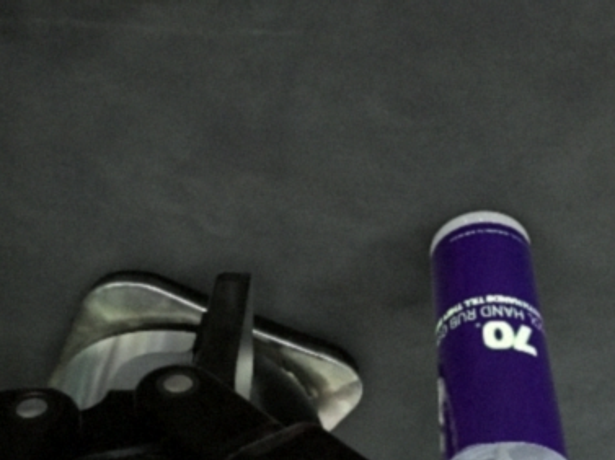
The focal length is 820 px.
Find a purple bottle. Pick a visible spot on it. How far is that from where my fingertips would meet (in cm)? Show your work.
Where the fingertips would meet: at (463, 290), depth ≈ 16.8 cm
Purple bottle: at (509, 410), depth ≈ 30.2 cm
Forward = object depth - fingertip depth = 30.2 - 16.8 = 13.4 cm
Right of the fingertips ≈ 4.5 cm
Down from the fingertips ≈ 3.8 cm
Total distance = √(forward² + right² + down²) = √(13.4² + 4.5² + 3.8²) = 14.6 cm
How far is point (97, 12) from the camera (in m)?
0.325
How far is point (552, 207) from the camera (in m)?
0.380
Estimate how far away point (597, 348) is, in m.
0.448
